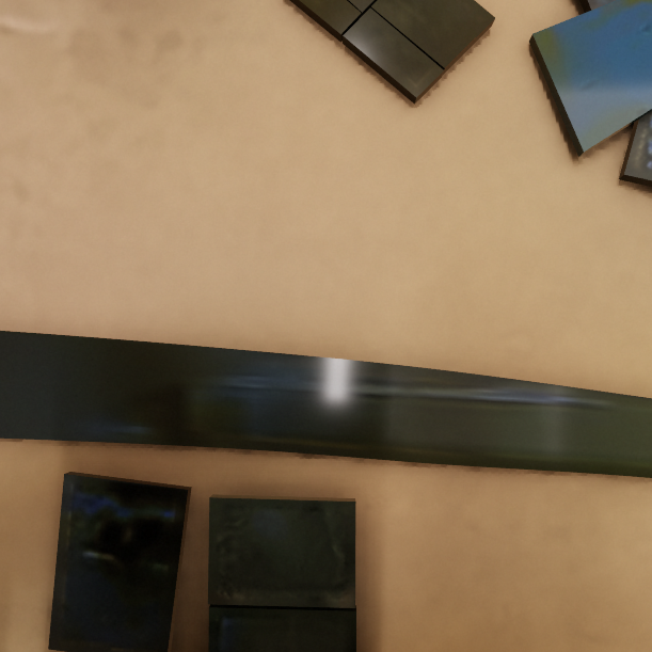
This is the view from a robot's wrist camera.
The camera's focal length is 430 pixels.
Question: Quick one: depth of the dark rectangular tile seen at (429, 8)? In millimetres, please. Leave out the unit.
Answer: 101

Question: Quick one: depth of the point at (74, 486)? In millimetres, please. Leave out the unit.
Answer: 88

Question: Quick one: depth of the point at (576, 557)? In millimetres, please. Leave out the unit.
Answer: 86

